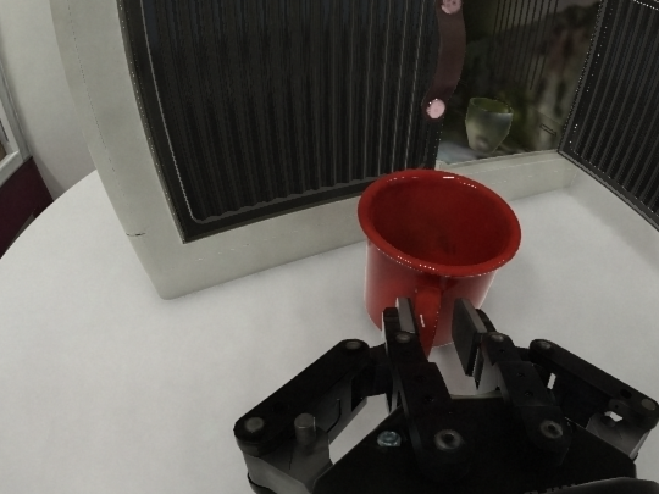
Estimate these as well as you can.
farther item, the small container near (x=482, y=131) vs the point at (x=259, y=432): small container near (x=482, y=131)
shallower of the point at (x=509, y=304) and the point at (x=463, y=490): point at (x=463, y=490)
direct distance the small container near (x=482, y=131)–the point at (x=536, y=93) (millimeters): 113
the point at (x=536, y=93) behind the point at (x=626, y=345) (depth) (millimeters): 175
distance camera to the point at (x=288, y=267) (millimeters): 266
the point at (x=519, y=342) camera distance (millimeters): 205
the point at (x=509, y=304) → the point at (x=519, y=342) length (millimeters): 34
